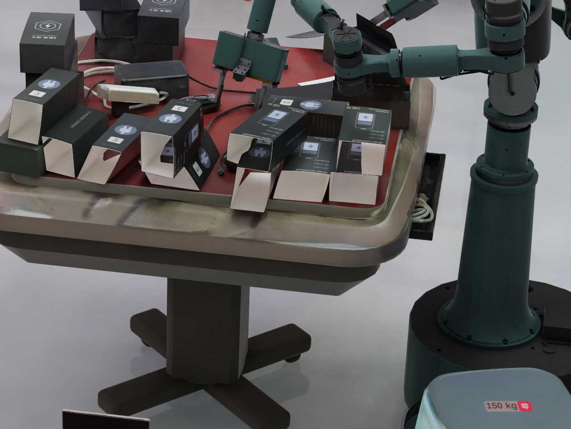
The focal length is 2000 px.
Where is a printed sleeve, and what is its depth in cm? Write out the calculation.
Position in the image: (291, 133)
Endpoints: (251, 115), (285, 157)
Apparent size = √((285 − 251)² + (157 − 115)²) = 54 px
Real size ≈ 11.7 cm
Distance = focal length × real size ÷ apparent size = 2000 × 11.7 ÷ 54 = 433.3 cm
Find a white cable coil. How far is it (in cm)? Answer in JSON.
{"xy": [422, 200], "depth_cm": 447.1}
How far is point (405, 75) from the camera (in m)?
4.12
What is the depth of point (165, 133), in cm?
418.4
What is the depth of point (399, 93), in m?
4.57
